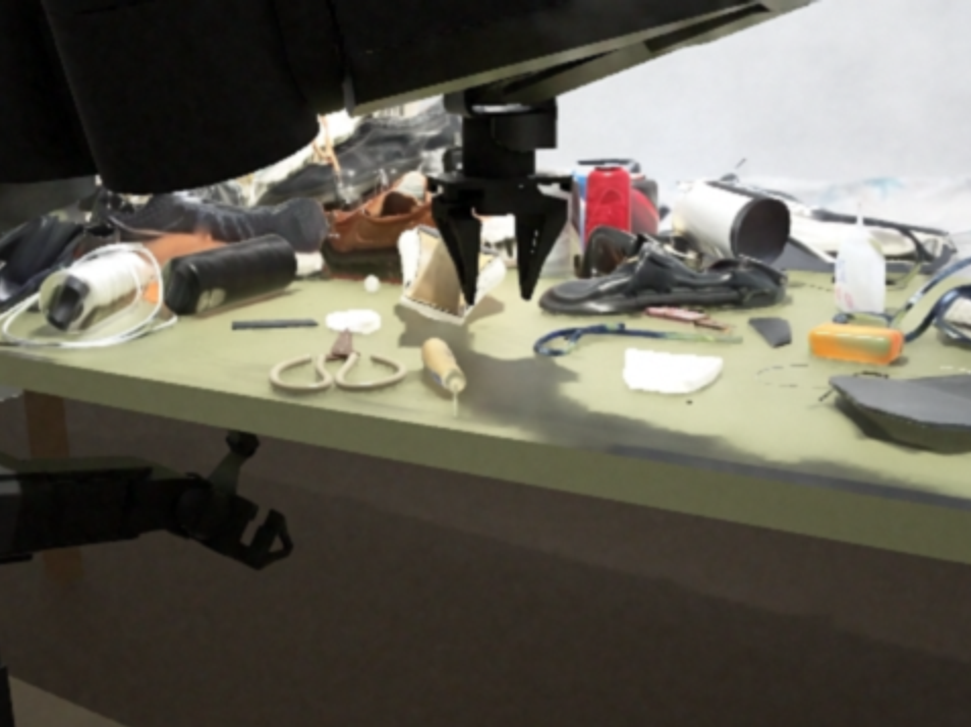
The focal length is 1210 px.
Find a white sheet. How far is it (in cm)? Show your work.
Pixel: (650, 371)
Endpoints: (625, 368), (714, 377)
Size in pixels = sqrt((714 - 625)^2 + (377 - 368)^2) = 89 px
Real size ≈ 6.6 cm
Depth = focal length * real size / size in pixels = 1210 * 6.6 / 89 = 89.7 cm
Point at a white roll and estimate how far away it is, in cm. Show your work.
Pixel: (725, 222)
Endpoints: (671, 212), (789, 229)
Size in pixels = sqrt((789 - 671)^2 + (229 - 212)^2) = 119 px
Real size ≈ 12.0 cm
Depth = focal length * real size / size in pixels = 1210 * 12.0 / 119 = 122.0 cm
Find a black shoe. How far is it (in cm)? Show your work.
Pixel: (605, 298)
Endpoints: (563, 282), (785, 272)
Size in pixels = sqrt((785 - 563)^2 + (282 - 272)^2) = 222 px
Real size ≈ 21.4 cm
Depth = focal length * real size / size in pixels = 1210 * 21.4 / 222 = 116.6 cm
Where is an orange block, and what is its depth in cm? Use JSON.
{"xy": [817, 345], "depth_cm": 97.0}
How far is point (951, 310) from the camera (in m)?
0.983
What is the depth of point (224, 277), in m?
1.228
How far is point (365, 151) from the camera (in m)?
1.515
